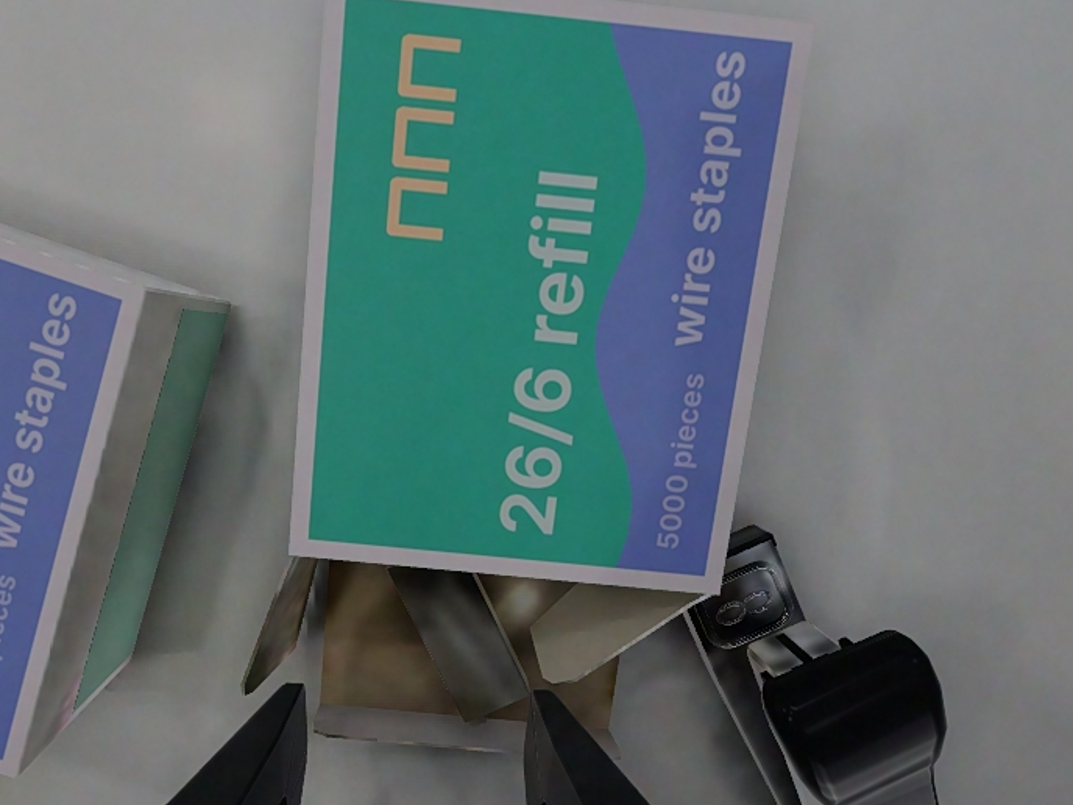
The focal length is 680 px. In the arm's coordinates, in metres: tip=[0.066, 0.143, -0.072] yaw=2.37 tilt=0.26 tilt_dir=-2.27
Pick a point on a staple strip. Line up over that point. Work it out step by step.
Staple strip: pixel (474, 663)
Where the gripper would land: (420, 661)
Gap right in the picture: about 0.009 m
Gap up in the picture: about 0.003 m
Picture right, in the arm's axes = (cos(yaw), sin(yaw)) = (cos(2.37), sin(2.37)) = (-0.717, 0.697)
Picture up, in the arm's axes = (-sin(yaw), cos(yaw)) = (-0.697, -0.717)
Move = gap right * picture right + gap up * picture up = 0.009 * (-0.717, 0.697) + 0.003 * (-0.697, -0.717) = (-0.009, 0.004) m
Goal = tip + move = (0.066, 0.143) + (-0.009, 0.004) = (0.057, 0.147) m
Length of the move = sqrt((-0.009)^2 + 0.004^2) = 0.010 m
Lined up before the move (within 0.02 m)? 0.010 < 0.02, so yes
